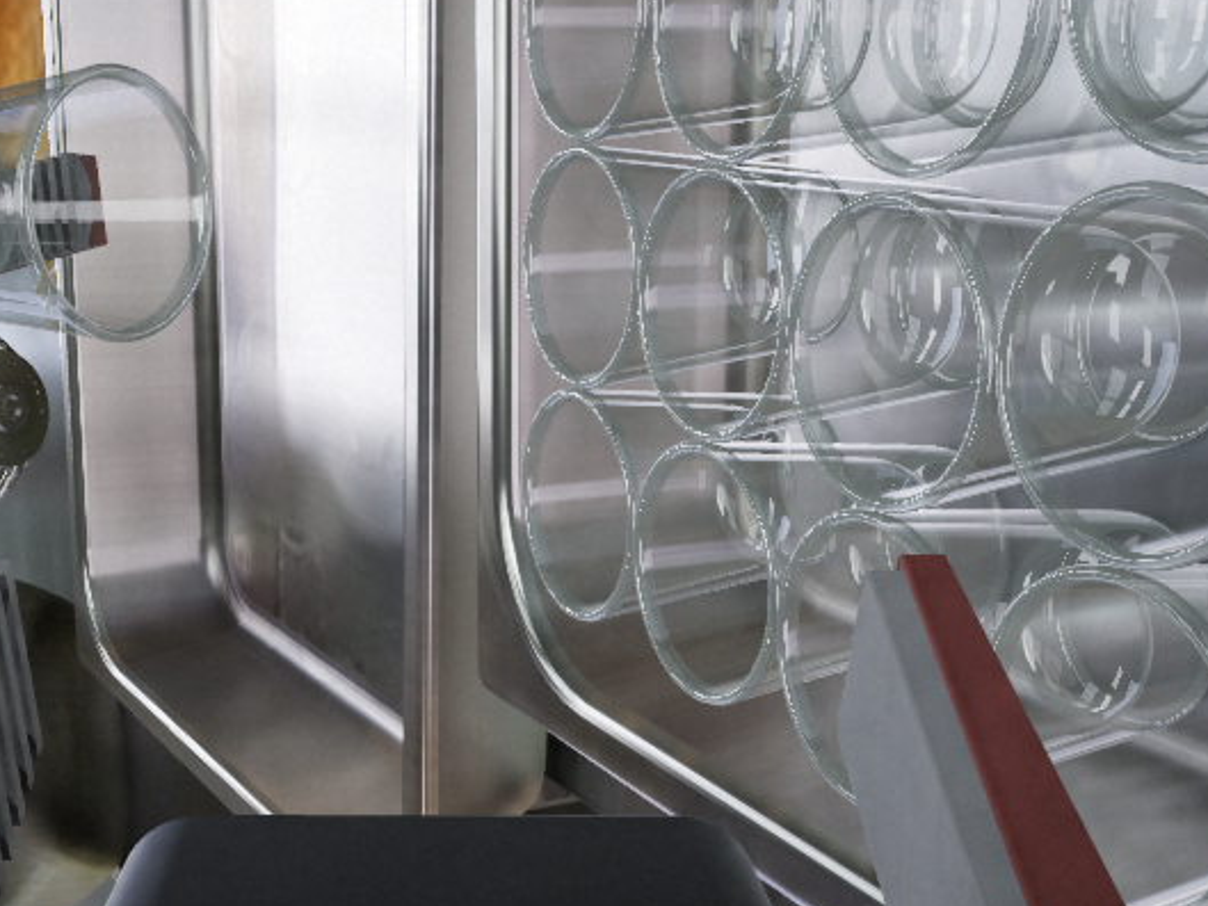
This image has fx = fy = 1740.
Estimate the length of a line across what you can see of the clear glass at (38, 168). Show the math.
Physical size ≈ 4.7 cm
Edges: (15, 323), (52, 75)
Size in pixels = √((52 − 15)² + (323 − 75)²) = 251 px
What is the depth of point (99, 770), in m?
1.132
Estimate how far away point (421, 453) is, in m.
0.468
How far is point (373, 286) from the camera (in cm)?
61.4
